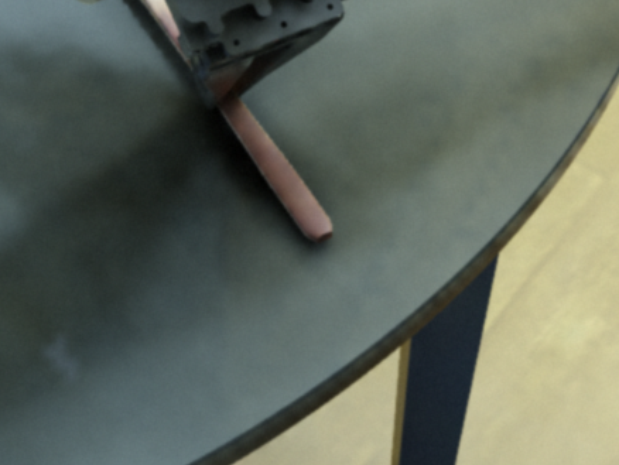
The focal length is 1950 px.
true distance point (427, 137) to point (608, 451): 0.87 meters.
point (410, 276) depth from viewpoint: 0.76 meters.
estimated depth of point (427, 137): 0.80 meters.
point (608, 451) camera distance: 1.62 meters.
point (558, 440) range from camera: 1.63 meters.
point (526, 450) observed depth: 1.62 meters.
